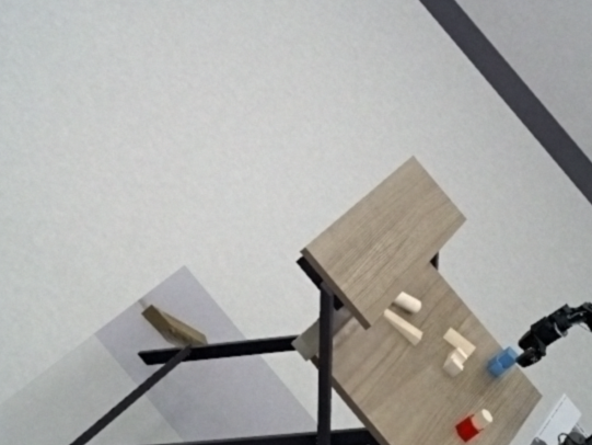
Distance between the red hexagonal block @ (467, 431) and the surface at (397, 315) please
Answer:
0.9 ft
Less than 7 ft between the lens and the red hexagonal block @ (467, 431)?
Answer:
no
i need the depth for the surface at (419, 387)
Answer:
13.0 ft
